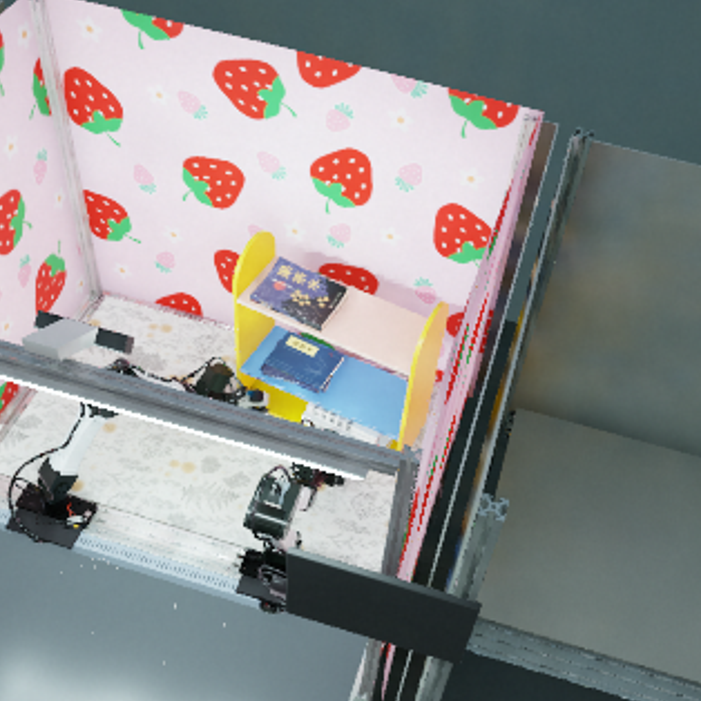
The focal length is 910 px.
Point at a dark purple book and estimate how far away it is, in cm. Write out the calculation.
Location: (295, 298)
Edges: (265, 277), (336, 310)
Size in pixels = √((336 - 265)² + (310 - 277)²) = 78 px
Physical size ≈ 20.7 cm
Depth = focal length · physical size / size in pixels = 910 · 20.7 / 78 = 241.5 cm
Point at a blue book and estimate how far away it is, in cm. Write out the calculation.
Location: (318, 371)
Edges: (274, 346), (332, 373)
Size in pixels = √((332 - 274)² + (373 - 346)²) = 64 px
Physical size ≈ 18.4 cm
Depth = focal length · physical size / size in pixels = 910 · 18.4 / 64 = 261.6 cm
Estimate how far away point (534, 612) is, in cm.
228.1
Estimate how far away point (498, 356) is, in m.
3.879
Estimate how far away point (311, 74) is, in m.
2.131
